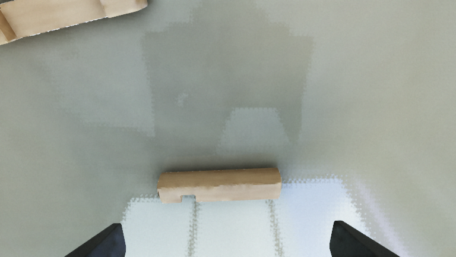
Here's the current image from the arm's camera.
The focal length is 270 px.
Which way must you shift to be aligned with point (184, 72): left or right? Left
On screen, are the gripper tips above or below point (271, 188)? Below
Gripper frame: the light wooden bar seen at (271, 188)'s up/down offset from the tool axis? Up by 0.5 centimeters
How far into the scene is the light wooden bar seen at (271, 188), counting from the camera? 12.2 centimeters
